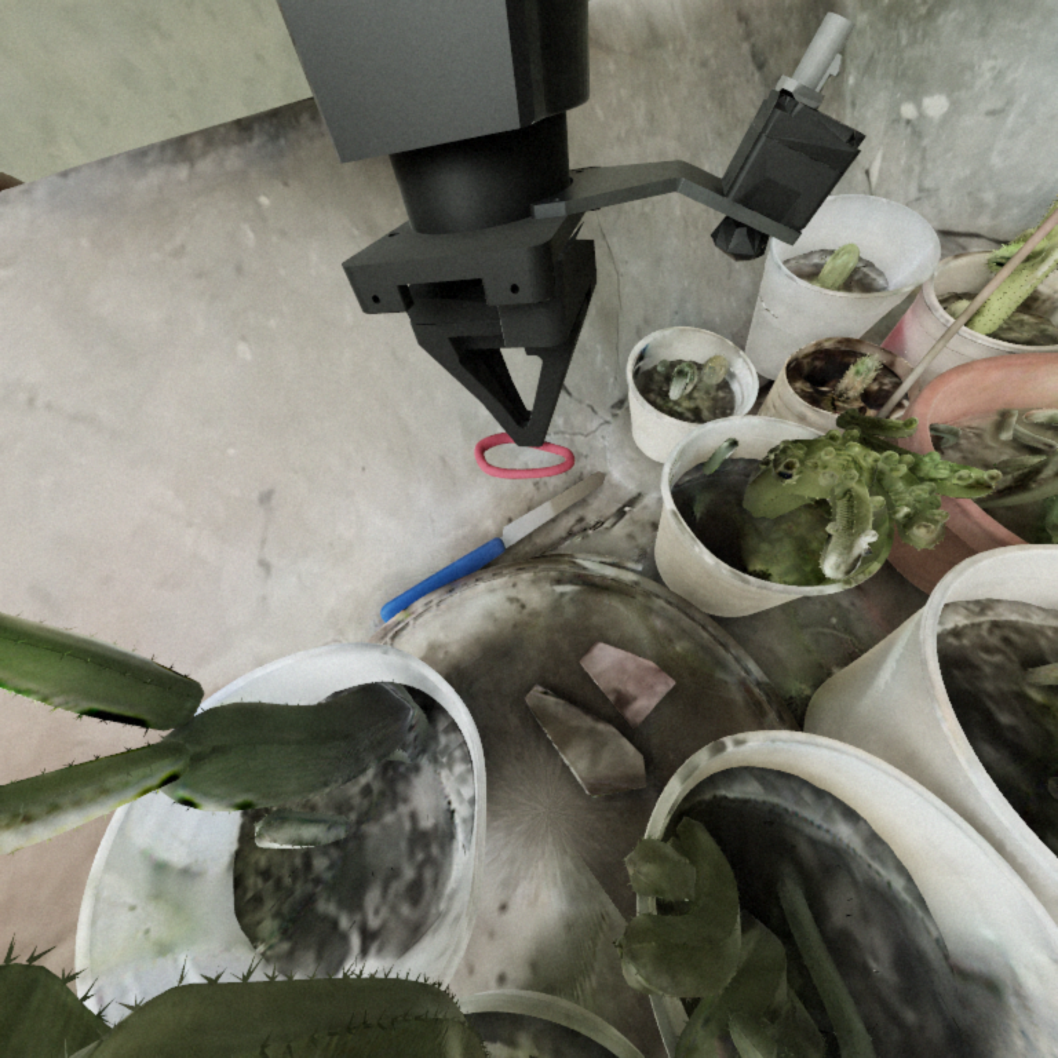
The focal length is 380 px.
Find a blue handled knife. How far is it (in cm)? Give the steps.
Location: (569, 495)
Edges: (382, 618), (604, 475)
Size in the image = √((604 - 382)² + (618 - 475)²) = 264 px
Actual size ≈ 20.0 cm
Depth = focal length × actual size / size in the image = 380 × 20.0 / 264 = 28.8 cm
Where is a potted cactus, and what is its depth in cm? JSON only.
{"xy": [28, 1004], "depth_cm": 3.0}
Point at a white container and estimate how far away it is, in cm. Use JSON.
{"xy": [130, 907], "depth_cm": 10.8}
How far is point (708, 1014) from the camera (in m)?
0.099
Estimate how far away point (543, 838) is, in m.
0.186
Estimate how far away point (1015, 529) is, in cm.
21.1
